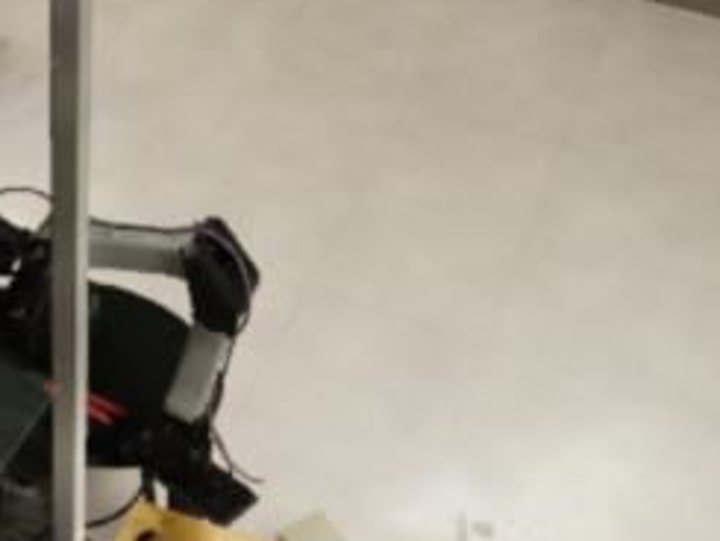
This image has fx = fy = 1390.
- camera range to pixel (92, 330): 7 ft
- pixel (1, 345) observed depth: 6 ft
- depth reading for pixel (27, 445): 7 ft
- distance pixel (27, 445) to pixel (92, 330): 1 ft
